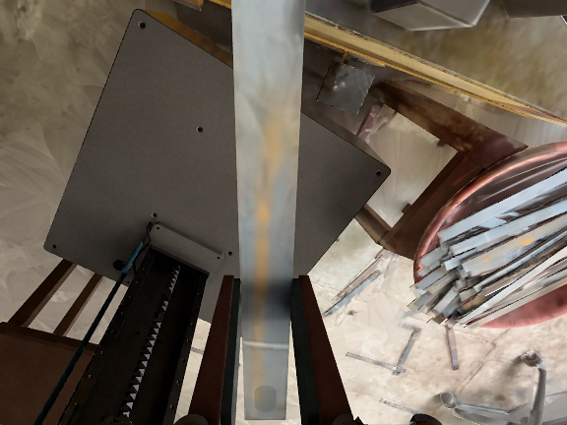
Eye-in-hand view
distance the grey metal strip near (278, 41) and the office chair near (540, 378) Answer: Approx. 72.7 inches
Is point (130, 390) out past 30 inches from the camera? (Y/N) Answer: N
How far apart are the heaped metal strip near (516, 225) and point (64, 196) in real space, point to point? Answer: Approx. 33.3 inches
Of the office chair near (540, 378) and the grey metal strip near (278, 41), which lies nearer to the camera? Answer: The grey metal strip
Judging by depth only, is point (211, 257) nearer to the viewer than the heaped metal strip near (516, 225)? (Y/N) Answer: N
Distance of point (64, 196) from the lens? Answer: Approx. 28.4 inches
